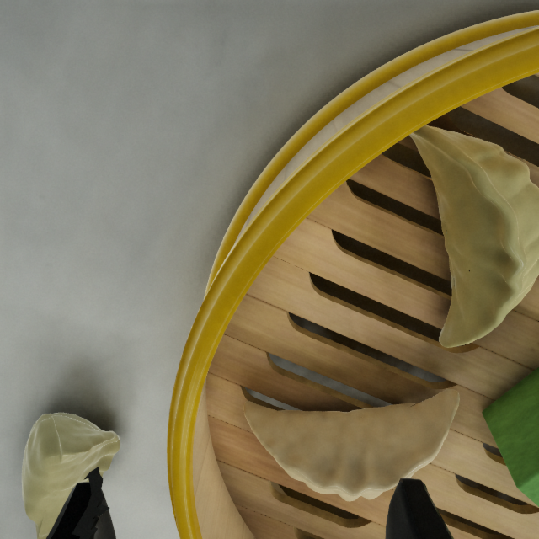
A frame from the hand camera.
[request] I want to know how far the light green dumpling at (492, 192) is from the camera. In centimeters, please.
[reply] approximately 12.9 centimeters
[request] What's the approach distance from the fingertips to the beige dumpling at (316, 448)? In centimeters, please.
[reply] approximately 3.9 centimeters
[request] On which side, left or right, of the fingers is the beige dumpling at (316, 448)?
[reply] right
